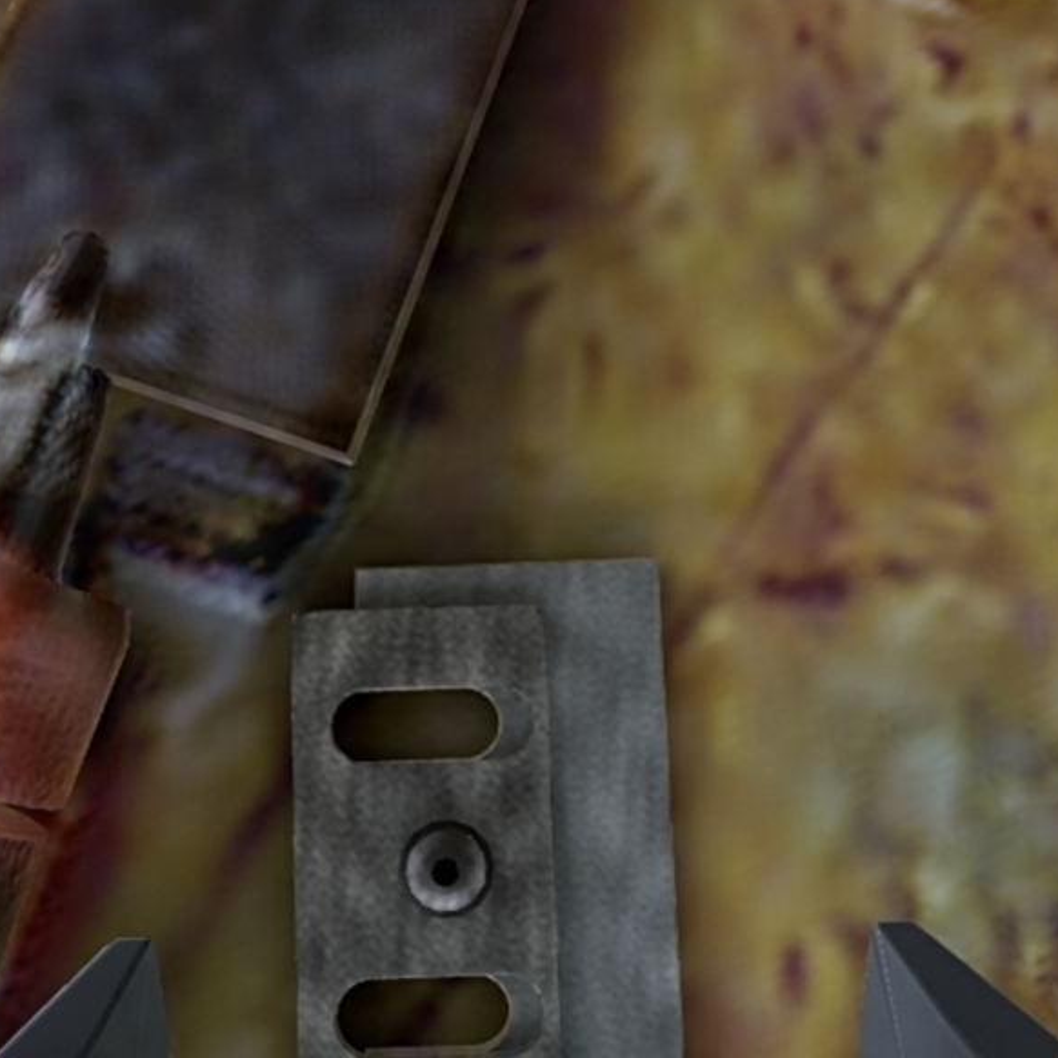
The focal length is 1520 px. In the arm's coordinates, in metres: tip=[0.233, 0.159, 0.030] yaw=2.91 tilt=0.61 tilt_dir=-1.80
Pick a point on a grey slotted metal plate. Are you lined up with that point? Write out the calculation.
Grey slotted metal plate: pixel (406, 880)
Going straight down, the gripper lands at: (509, 947)
Offset right in the image ≈ -0.010 m
Offset up in the image ≈ 0.006 m
Image right, in the arm's axes = (cos(yaw), sin(yaw)) = (cos(2.91), sin(2.91)) = (-0.973, 0.230)
Image up, in the arm's axes = (-sin(yaw), cos(yaw)) = (-0.230, -0.973)
Move = offset right × image right + offset up × image up = -0.010 × (-0.973, 0.230) + 0.006 × (-0.230, -0.973) = (0.008, -0.008) m
Goal = tip + move = (0.233, 0.159) + (0.008, -0.008) = (0.241, 0.151) m
Length of the move = √(0.008² + (-0.008)²) = 0.011 m
Lined up (within 0.02 m)? 0.011 < 0.02, so yes
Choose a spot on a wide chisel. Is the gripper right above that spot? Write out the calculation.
Wide chisel: pixel (195, 188)
Going straight down, the gripper lands at: (509, 947)
Offset right in the image ≈ -0.026 m
Offset up in the image ≈ 0.069 m
Image right, in the arm's axes = (cos(yaw), sin(yaw)) = (cos(2.91), sin(2.91)) = (-0.973, 0.230)
Image up, in the arm's axes = (-sin(yaw), cos(yaw)) = (-0.230, -0.973)
Move = offset right × image right + offset up × image up = -0.026 × (-0.973, 0.230) + 0.069 × (-0.230, -0.973) = (0.009, -0.073) m
Goal = tip + move = (0.233, 0.159) + (0.009, -0.073) = (0.242, 0.086) m
Length of the move = √(0.009² + (-0.073)²) = 0.074 m
Lined up (within 0.02 m)? 0.074 ≥ 0.02, so no
